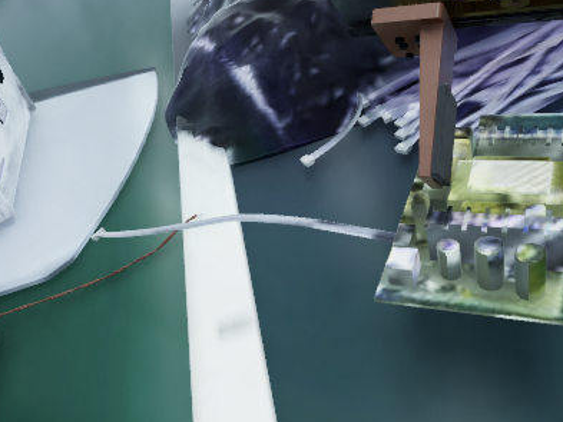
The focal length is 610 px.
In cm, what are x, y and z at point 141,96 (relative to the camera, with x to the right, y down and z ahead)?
(-14.7, -12.0, 63.1)

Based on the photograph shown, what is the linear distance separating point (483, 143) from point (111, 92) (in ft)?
1.614

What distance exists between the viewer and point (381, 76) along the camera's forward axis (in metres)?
0.484

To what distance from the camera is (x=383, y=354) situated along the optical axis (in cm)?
30.7

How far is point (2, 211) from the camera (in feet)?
1.635

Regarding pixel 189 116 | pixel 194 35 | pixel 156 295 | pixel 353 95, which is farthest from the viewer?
pixel 194 35

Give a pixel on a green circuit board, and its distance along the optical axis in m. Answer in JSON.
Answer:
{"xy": [479, 256], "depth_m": 0.226}

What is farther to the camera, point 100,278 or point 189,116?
point 189,116

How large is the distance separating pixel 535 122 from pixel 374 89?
21.6 centimetres

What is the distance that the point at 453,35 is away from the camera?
0.261 m

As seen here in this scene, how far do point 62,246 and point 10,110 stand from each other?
0.215 meters

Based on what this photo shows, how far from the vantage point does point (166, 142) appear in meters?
0.545

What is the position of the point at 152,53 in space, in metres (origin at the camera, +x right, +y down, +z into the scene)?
(-0.156, -0.190, 0.729)

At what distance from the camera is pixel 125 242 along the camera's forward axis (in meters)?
0.446

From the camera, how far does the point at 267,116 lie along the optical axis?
1.582ft

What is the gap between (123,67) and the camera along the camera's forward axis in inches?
28.44

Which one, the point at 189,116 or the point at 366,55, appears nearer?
the point at 366,55

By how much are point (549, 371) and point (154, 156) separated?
36.3 cm
